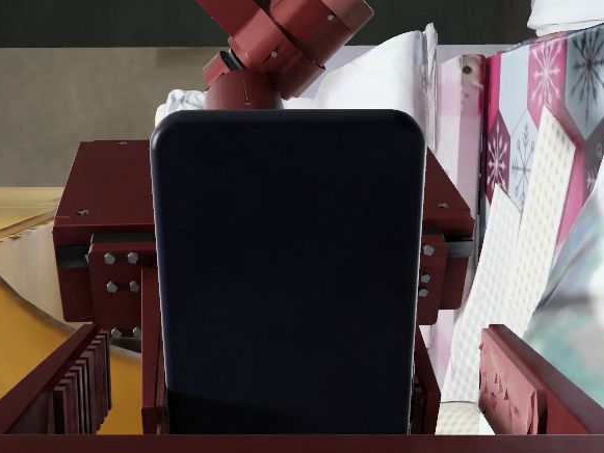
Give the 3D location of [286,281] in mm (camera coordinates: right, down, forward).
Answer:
(-4, 15, 211)

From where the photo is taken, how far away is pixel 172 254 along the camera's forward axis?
208 mm

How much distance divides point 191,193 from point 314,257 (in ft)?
0.121

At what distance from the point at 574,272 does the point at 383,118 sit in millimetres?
182

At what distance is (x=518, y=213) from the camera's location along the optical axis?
0.743m

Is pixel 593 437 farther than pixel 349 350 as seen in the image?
No

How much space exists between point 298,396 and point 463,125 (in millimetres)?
672

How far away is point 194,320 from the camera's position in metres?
0.215

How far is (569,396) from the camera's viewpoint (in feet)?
0.480

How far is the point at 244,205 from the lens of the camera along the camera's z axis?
0.203 meters

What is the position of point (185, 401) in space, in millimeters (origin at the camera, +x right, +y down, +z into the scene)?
(-34, 51, 224)

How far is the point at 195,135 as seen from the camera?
19.6 cm

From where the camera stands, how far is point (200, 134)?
0.643 feet

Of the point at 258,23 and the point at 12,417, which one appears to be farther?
the point at 258,23

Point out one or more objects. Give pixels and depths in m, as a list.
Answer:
- white dotted strip (551, 182): 0.648 m
- smartphone (248, 254): 0.208 m

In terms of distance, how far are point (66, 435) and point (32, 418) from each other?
0.143 feet

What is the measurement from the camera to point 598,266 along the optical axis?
312mm

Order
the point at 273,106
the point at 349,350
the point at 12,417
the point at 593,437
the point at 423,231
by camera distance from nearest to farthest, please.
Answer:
the point at 593,437
the point at 12,417
the point at 349,350
the point at 423,231
the point at 273,106
